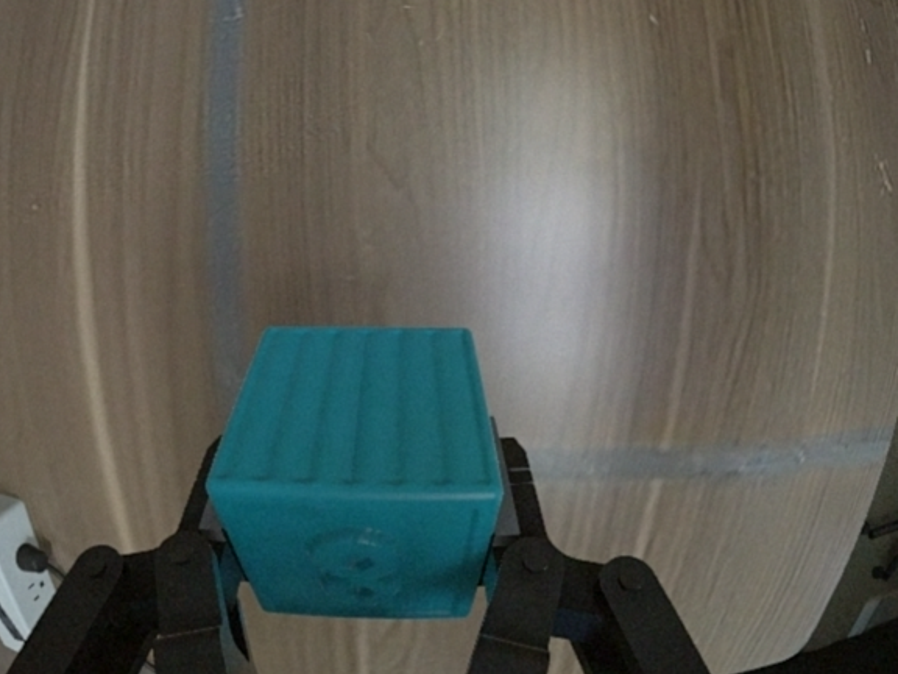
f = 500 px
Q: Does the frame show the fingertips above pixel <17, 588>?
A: Yes.
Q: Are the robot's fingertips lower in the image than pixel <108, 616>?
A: No.
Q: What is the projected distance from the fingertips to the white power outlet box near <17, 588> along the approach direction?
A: Around 1.2 in forward.
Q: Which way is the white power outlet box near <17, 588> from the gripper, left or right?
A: Left for the white power outlet box near <17, 588>.
